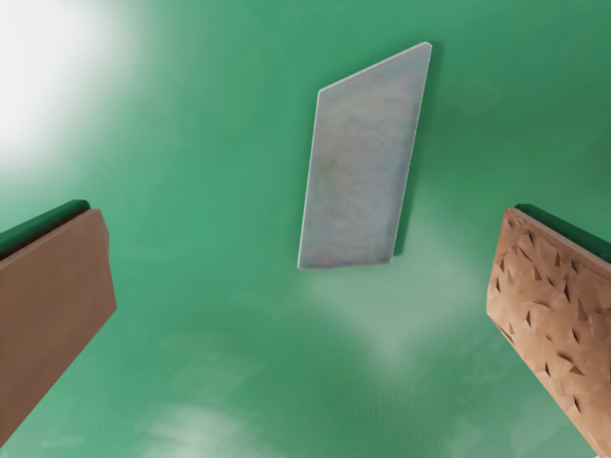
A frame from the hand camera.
Q1. Judging by the image, how wide do you think the flat plate is in mm?
A1. 33 millimetres.

Q2. What's the z-distance of the flat plate from the camera in mm?
A2. 126 millimetres.

Q3. Measure longest side of the flat plate. Give it in mm.
A3. 74 millimetres.

